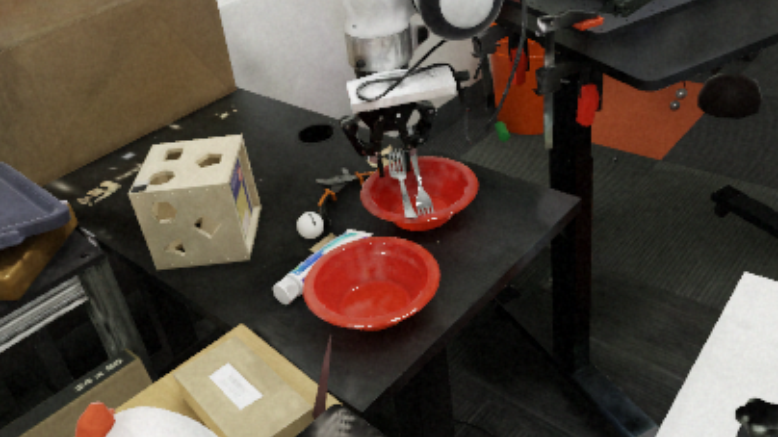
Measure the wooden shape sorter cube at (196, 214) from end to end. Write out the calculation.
Actual span: about 19.4 cm
Opposite edges: (188, 140), (202, 265)
Span in pixels = sqrt((202 - 188)^2 + (265 - 140)^2) = 126 px
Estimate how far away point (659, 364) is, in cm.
175.1
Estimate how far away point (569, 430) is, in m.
1.63
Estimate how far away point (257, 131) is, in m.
1.43
